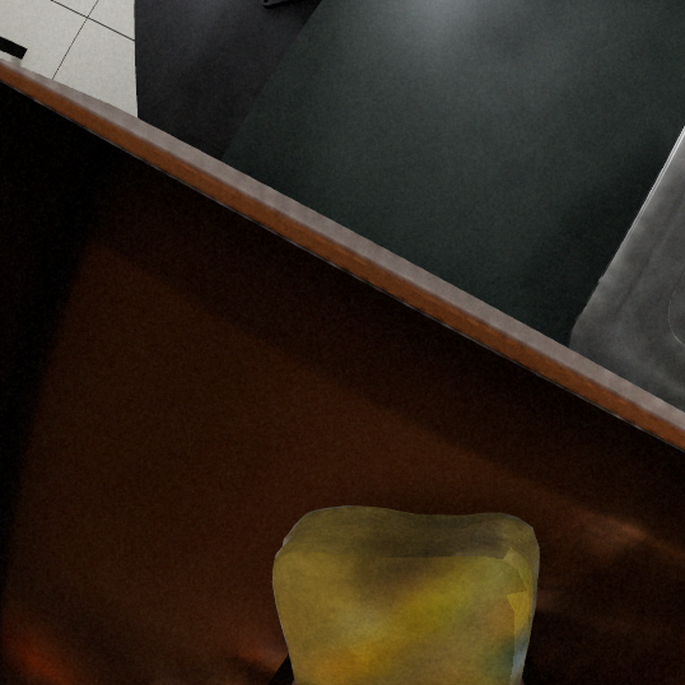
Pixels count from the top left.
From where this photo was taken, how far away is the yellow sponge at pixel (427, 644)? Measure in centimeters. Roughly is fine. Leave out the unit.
11

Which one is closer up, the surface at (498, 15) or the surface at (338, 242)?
surface at (338, 242)

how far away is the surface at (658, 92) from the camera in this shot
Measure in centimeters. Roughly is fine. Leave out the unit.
17

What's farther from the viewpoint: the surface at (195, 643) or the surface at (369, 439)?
surface at (195, 643)

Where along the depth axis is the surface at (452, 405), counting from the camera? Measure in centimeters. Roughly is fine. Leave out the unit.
16

